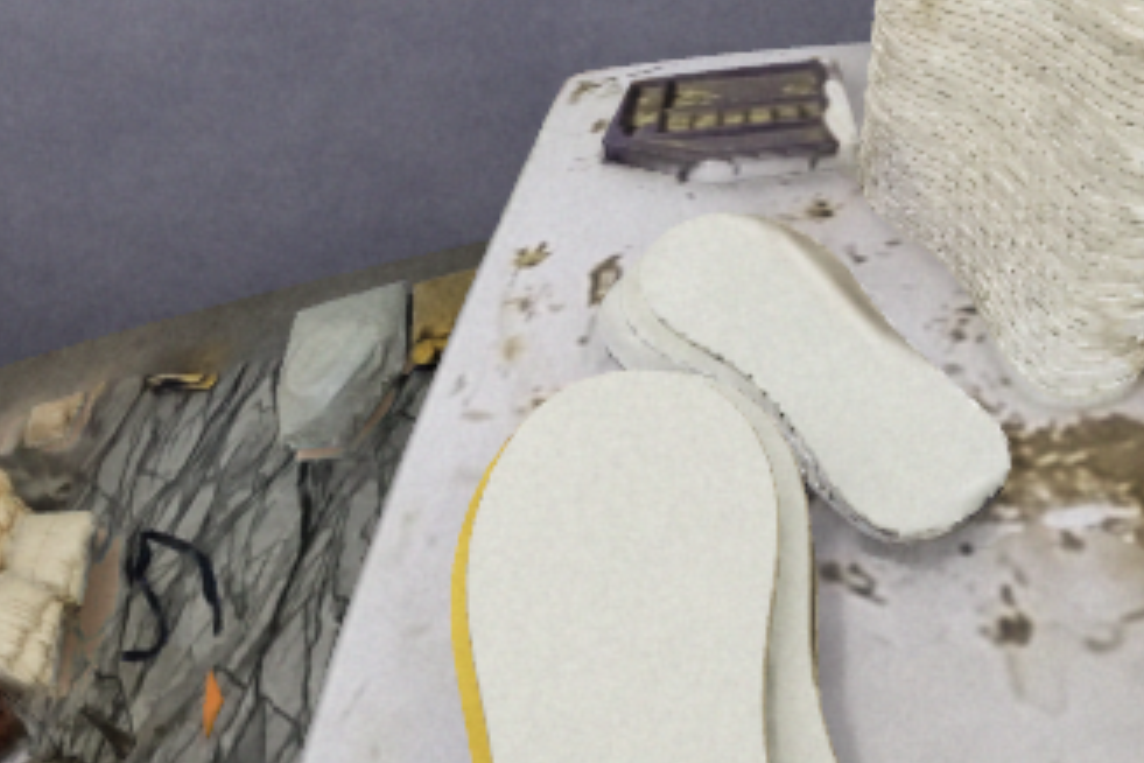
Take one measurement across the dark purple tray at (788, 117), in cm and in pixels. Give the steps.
Physical size ≈ 13.0 cm
Edge pixels: (602, 140), (849, 111)
Size in pixels = √((849 - 602)² + (140 - 111)²) = 249 px
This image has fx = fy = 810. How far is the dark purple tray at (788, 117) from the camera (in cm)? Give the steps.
Distance from the camera = focal length × physical size / size in pixels = 810 × 13.0 / 249 = 42.3 cm
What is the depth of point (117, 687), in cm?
108.9
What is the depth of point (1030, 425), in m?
0.257
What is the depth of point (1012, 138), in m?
0.261
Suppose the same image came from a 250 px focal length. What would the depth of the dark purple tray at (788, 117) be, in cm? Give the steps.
Distance from the camera = focal length × physical size / size in pixels = 250 × 13.0 / 249 = 13.1 cm
